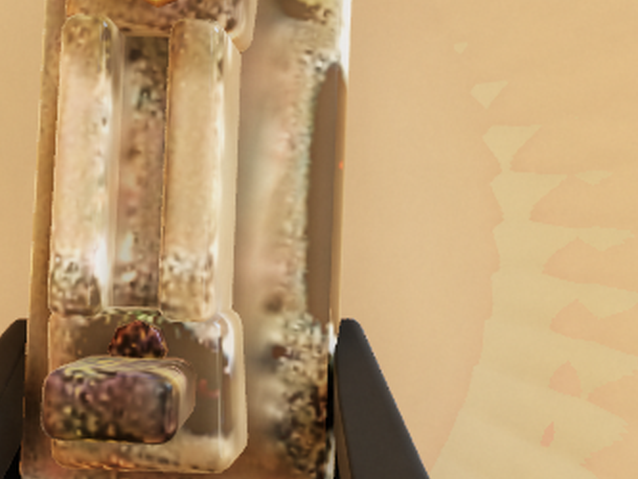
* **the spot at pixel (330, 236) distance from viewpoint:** 5 inches
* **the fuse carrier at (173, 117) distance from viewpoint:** 4 inches
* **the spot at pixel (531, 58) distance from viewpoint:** 6 inches
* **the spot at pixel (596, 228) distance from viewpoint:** 6 inches
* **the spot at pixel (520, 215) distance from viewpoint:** 6 inches
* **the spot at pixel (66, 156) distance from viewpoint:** 4 inches
